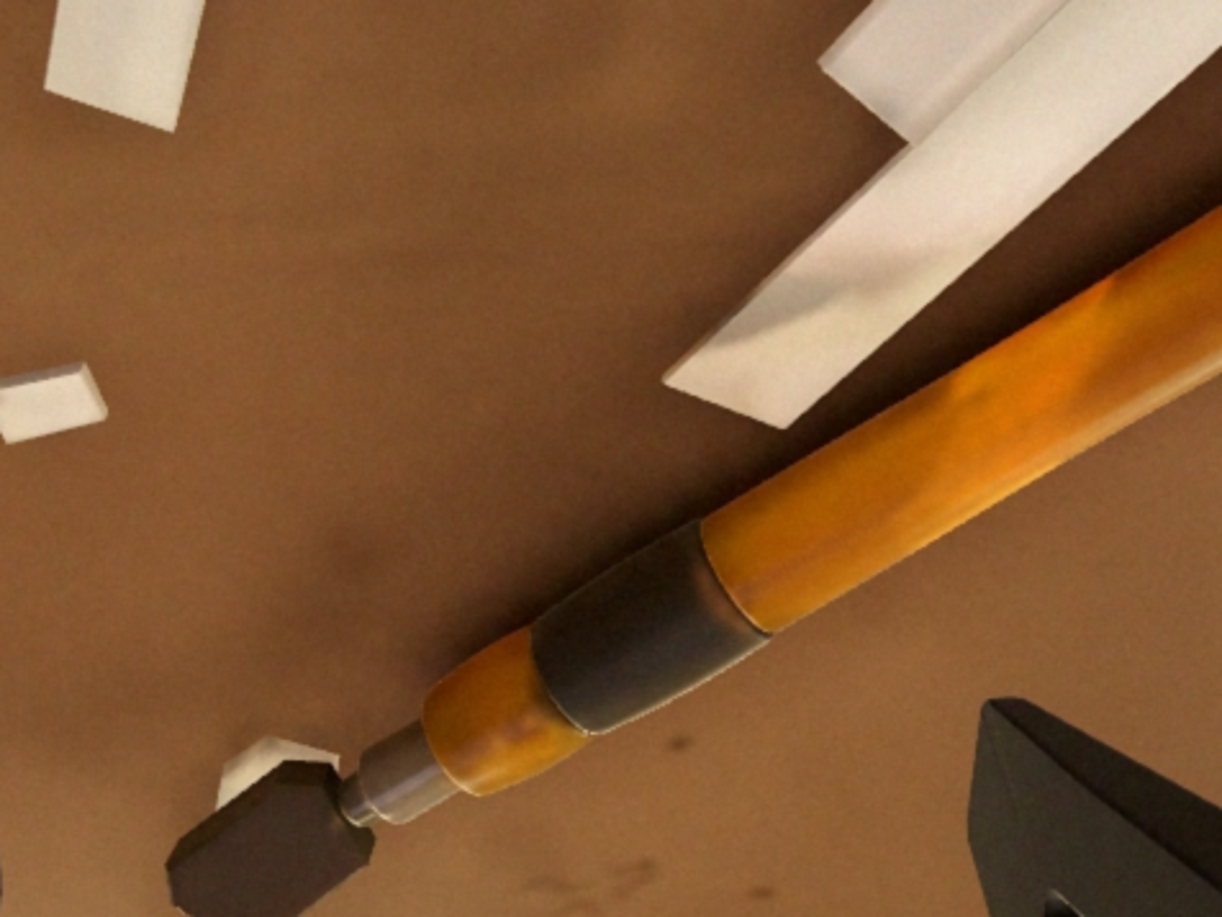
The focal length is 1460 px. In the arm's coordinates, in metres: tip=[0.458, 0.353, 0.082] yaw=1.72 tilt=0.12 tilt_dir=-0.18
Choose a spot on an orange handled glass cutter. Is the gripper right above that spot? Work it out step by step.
Orange handled glass cutter: pixel (234, 869)
Going straight down, the gripper lands at: (478, 410)
Error right in the image ~ -0.034 m
Error up in the image ~ -0.059 m
Image right, in the arm's axes = (cos(yaw), sin(yaw)) = (cos(1.72), sin(1.72)) = (-0.149, 0.989)
Image up, in the arm's axes = (-sin(yaw), cos(yaw)) = (-0.989, -0.149)
Move = error right * image right + error up * image up = -0.034 * (-0.149, 0.989) + (-0.059) * (-0.989, -0.149) = (0.063, -0.025) m
New position = tip + move = (0.458, 0.353) + (0.063, -0.025) = (0.521, 0.328) m
Length of the move = sqrt(0.063**2 + (-0.025)**2) = 0.068 m
Lined up (within 0.02 m)? 0.068 >= 0.02, so no
